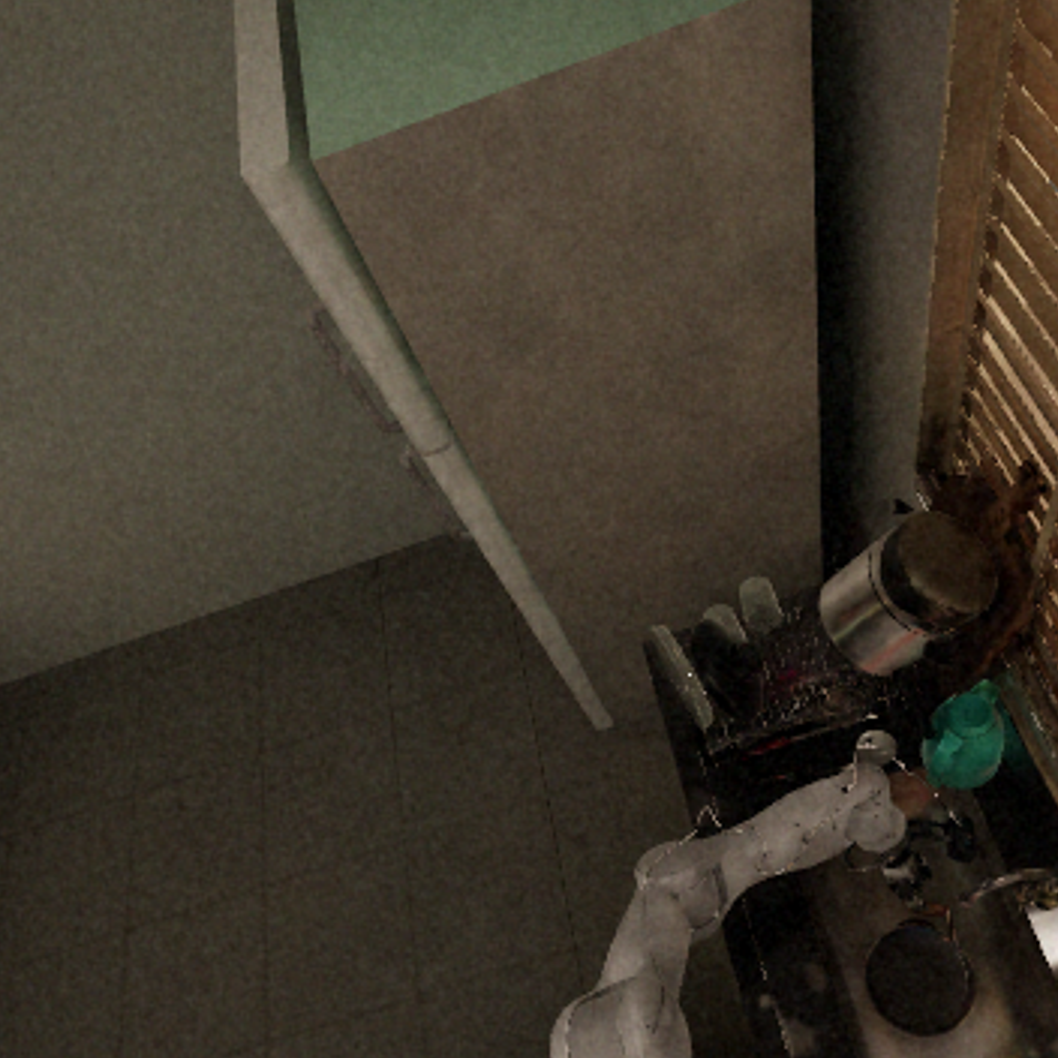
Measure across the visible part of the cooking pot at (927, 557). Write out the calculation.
Physical size ≈ 15.6 cm
Edge pixels: (881, 574), (991, 602)
Apparent size = √((991 - 881)² + (602 - 574)²) = 114 px
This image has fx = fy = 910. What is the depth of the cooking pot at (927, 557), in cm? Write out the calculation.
Distance from the camera = focal length · physical size / apparent size = 910 · 15.6 / 114 = 124.5 cm
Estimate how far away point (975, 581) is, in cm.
126.7
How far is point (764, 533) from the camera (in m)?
1.908
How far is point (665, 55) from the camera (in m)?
1.053
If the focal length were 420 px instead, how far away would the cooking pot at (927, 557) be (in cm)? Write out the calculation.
Distance from the camera = focal length · physical size / apparent size = 420 · 15.6 / 114 = 57.5 cm
